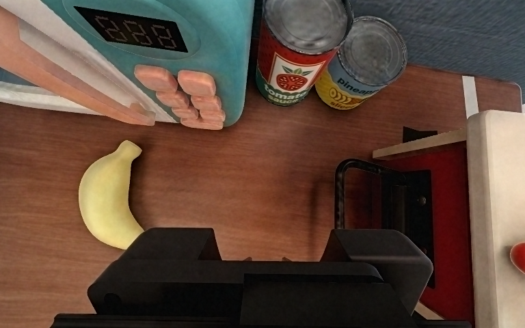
Prompt: Does the hand's line of travel pass the spot at pixel x=177, y=216 at a distance of 5 cm or less? (yes/no)
Response: No

Prompt: Does the hand's line of travel pass the spot at pixel x=232, y=253 at a distance of 2 cm or less? (yes/no)
Response: No

Prompt: Determine the displacement, expressed in the gripper frame, that brings the fingertips to the yellow banana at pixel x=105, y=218.
Response: Left 13.1 cm, up 3.5 cm, forward 0.9 cm

